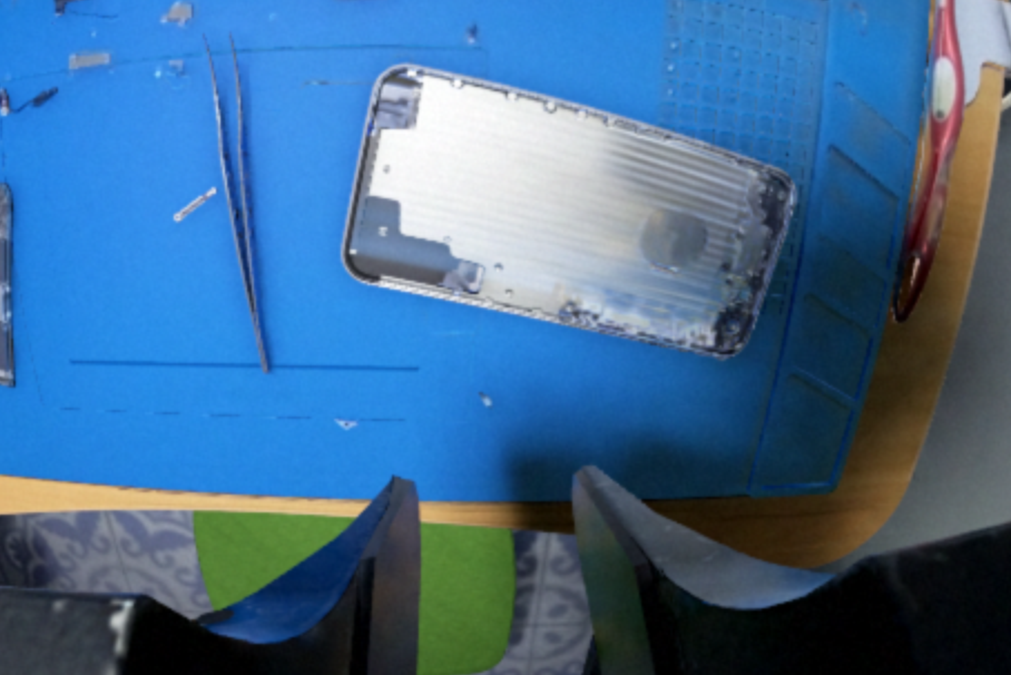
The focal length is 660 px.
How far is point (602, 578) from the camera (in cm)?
11.4
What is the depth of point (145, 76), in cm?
20.0
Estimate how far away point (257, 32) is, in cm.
19.7
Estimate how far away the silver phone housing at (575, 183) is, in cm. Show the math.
Actual span ~ 7.8 cm
Edges: (546, 320), (592, 107)
Span in pixels = sqrt((592 - 546)**2 + (320 - 107)**2) = 218 px
Depth = focal length * actual span / span in pixels = 660 * 7.8 / 218 = 23.6 cm
